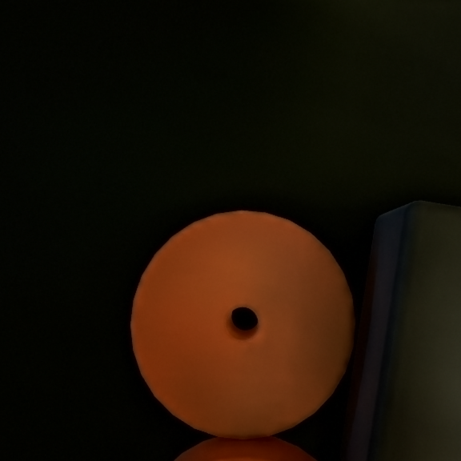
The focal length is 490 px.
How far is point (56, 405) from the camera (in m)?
0.089
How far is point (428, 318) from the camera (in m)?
0.065
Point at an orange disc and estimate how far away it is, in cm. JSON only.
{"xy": [289, 387], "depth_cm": 7.7}
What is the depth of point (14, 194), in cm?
9.2
